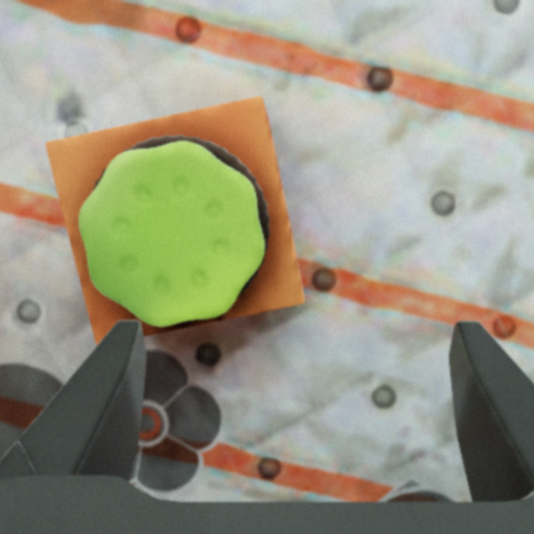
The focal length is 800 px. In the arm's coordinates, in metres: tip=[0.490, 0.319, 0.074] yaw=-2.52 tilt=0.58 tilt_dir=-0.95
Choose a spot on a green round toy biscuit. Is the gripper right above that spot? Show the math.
Green round toy biscuit: at (165, 199)
Going straight down, the gripper lands at: (293, 286)
Offset right in the image ≈ -0.031 m
Offset up in the image ≈ 0.025 m
Image right, in the arm's axes = (cos(yaw), sin(yaw)) = (cos(-2.52), sin(-2.52)) = (-0.813, -0.582)
Image up, in the arm's axes = (-sin(yaw), cos(yaw)) = (0.582, -0.813)
Move = offset right * image right + offset up * image up = -0.031 * (-0.813, -0.582) + 0.025 * (0.582, -0.813) = (0.040, -0.002) m
New position = tip + move = (0.490, 0.319) + (0.040, -0.002) = (0.530, 0.317) m
Length of the move = sqrt(0.040^2 + (-0.002)^2) = 0.040 m
Lined up (within 0.02 m)? 0.040 >= 0.02, so no
